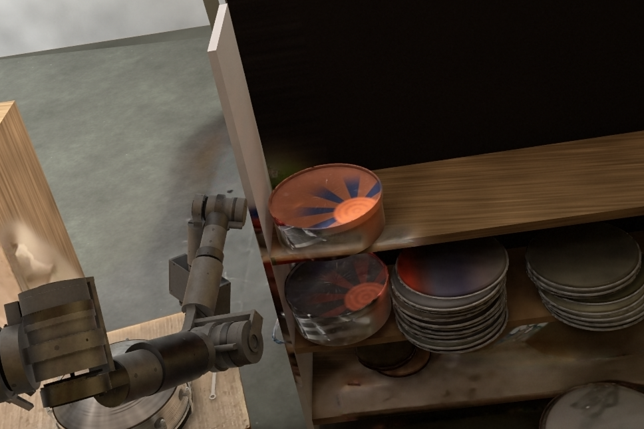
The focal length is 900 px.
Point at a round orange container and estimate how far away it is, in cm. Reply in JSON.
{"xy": [317, 199], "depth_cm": 195.0}
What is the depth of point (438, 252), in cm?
203.4
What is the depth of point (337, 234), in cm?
186.1
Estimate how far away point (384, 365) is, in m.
2.267
